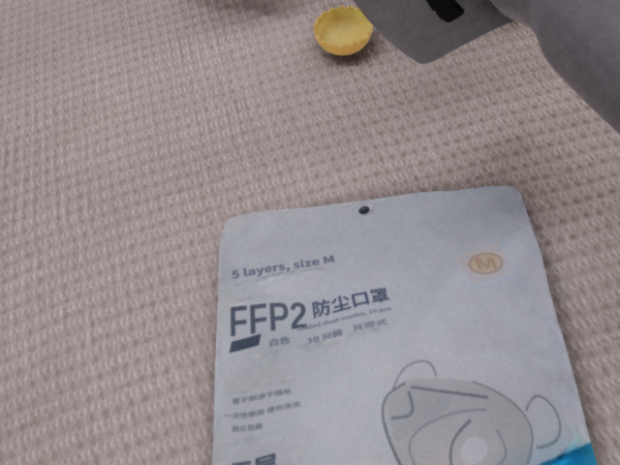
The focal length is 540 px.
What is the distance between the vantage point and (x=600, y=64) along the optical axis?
0.165 meters

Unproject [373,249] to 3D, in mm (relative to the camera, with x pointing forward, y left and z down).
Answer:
(331, -39, 10)

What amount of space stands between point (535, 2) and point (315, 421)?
0.211 m

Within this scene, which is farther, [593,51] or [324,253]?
[324,253]

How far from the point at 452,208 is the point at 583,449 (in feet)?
0.492

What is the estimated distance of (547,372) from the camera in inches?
10.89

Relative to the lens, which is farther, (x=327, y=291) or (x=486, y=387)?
(x=327, y=291)

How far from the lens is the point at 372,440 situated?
0.871ft

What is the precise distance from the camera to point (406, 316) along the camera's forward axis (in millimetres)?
294

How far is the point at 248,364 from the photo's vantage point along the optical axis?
1.014 feet

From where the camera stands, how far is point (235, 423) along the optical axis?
0.964 ft

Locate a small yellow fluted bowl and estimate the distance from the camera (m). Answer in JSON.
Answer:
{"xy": [341, 38], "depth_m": 0.445}

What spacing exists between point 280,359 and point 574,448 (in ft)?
0.504

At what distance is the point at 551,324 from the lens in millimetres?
290

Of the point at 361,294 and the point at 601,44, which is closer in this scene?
the point at 601,44

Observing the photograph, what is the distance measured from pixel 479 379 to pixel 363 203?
0.440 ft

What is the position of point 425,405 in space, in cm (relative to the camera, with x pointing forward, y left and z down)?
(26.7, -5.7, 8.5)

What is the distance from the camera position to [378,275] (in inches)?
12.48
